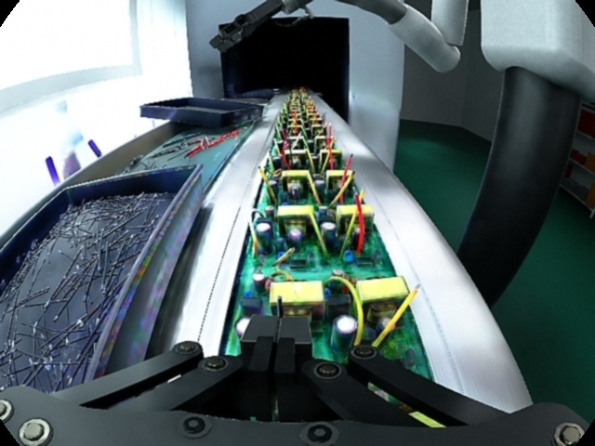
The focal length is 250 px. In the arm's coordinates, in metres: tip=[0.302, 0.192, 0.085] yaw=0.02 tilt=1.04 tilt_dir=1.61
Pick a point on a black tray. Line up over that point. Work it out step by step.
Black tray: pixel (228, 116)
Spot straight below the gripper: (288, 361)
Offset right in the picture ≈ -0.117 m
Offset up in the picture ≈ 0.384 m
Picture right, in the arm's axes = (cos(yaw), sin(yaw)) = (cos(0.02), sin(0.02)) = (1.000, 0.020)
Picture up, in the arm's axes = (-sin(yaw), cos(yaw)) = (-0.020, 1.000)
Move = offset right * picture right + offset up * picture up = -0.117 * (1.000, 0.020) + 0.384 * (-0.020, 1.000) = (-0.125, 0.382) m
New position = tip + move = (0.302, 0.192) + (-0.125, 0.382) = (0.177, 0.574) m
Length of the move = sqrt((-0.125)^2 + 0.382^2) = 0.402 m
Lined up to begin with (within 0.02 m)? 0.402 >= 0.02, so no
